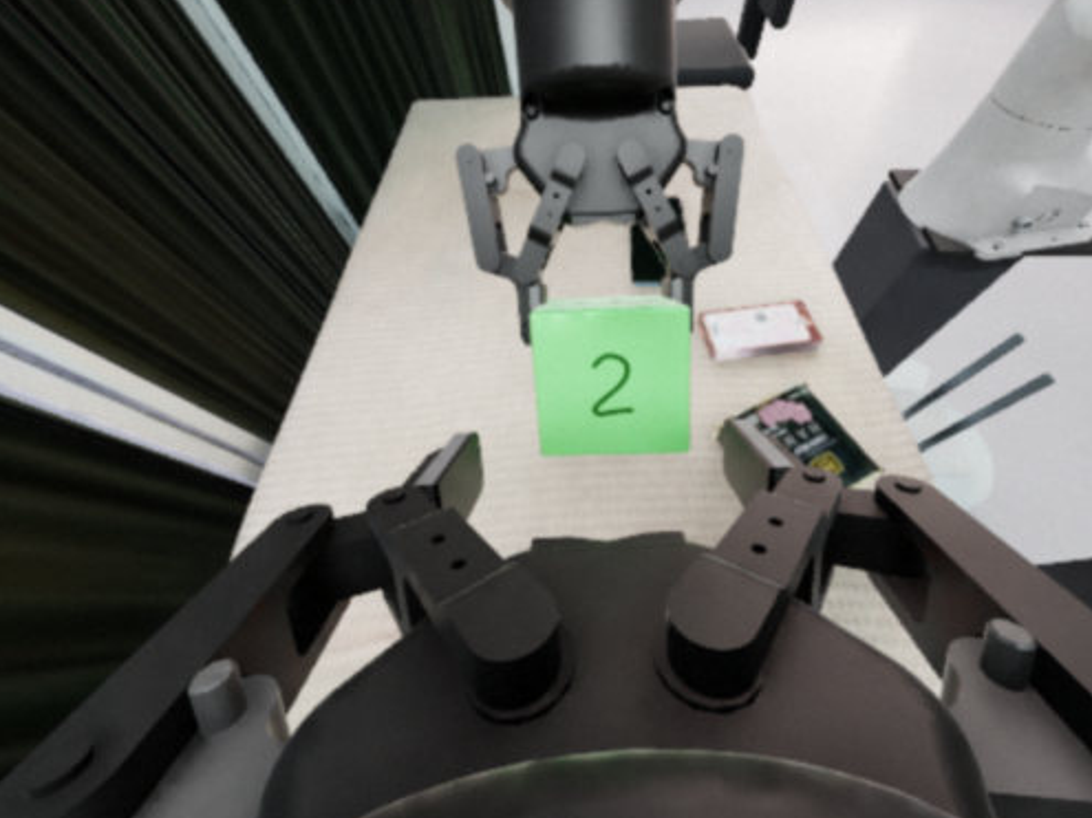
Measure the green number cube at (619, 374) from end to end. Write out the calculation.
Real span ≈ 7.0 cm
Edge pixels: (534, 377), (690, 373)
Apparent span = √((690 − 534)² + (377 − 373)²) = 156 px
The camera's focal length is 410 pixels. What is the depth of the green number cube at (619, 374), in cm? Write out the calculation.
Distance from the camera = focal length × real span / apparent span = 410 × 7.0 / 156 = 18.4 cm
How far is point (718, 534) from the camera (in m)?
0.349
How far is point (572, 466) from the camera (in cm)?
38.3
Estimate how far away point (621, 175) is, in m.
0.197
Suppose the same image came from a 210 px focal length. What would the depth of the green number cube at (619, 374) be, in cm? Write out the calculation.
Distance from the camera = focal length × real span / apparent span = 210 × 7.0 / 156 = 9.4 cm
